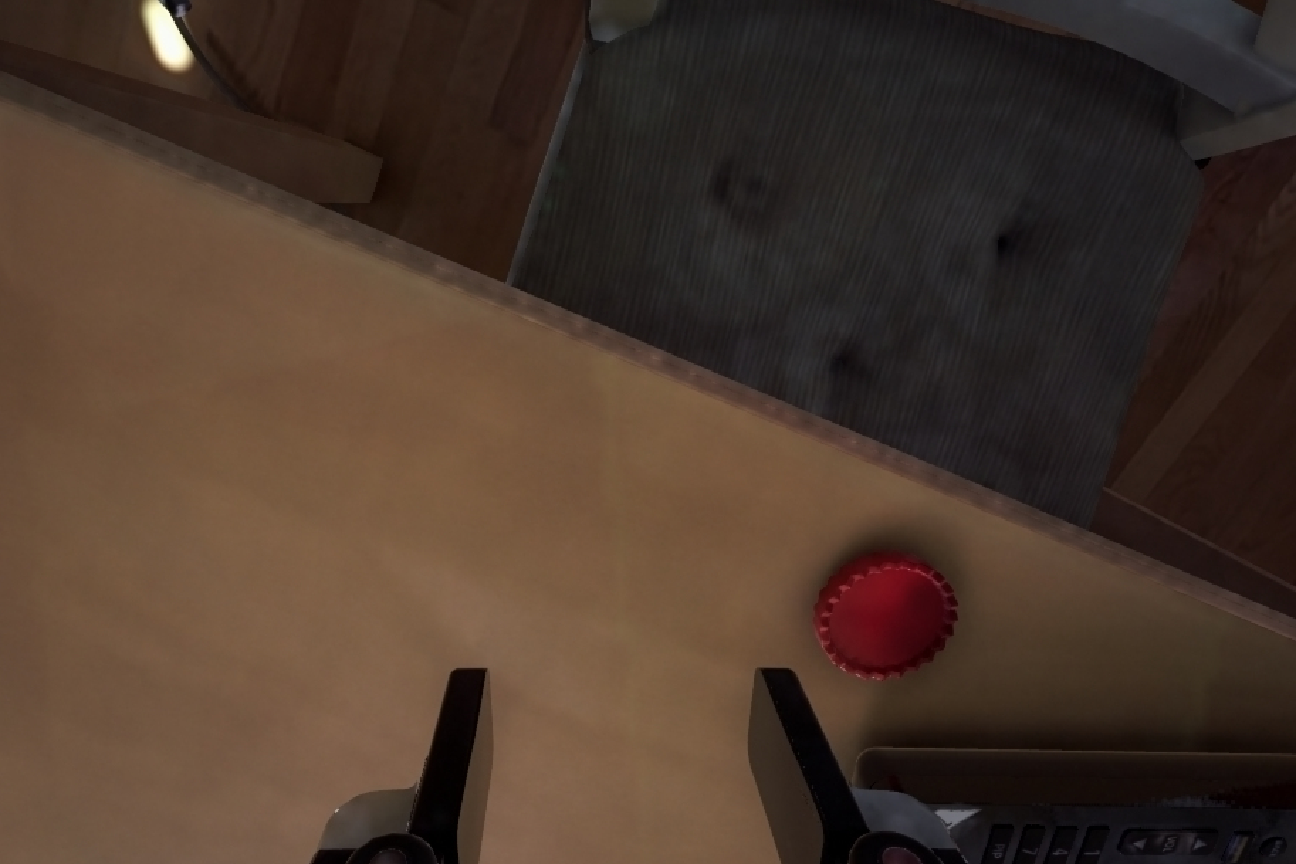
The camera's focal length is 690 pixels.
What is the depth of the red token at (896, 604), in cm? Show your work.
Physical size ~ 3.2 cm
Edges: (833, 661), (936, 569)
Size in pixels = sqrt((936 - 833)**2 + (661 - 569)**2) = 138 px
Depth = focal length * physical size / size in pixels = 690 * 3.2 / 138 = 16.0 cm
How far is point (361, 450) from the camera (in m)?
0.153
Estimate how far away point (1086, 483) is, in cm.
44.4
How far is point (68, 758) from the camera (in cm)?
17.9
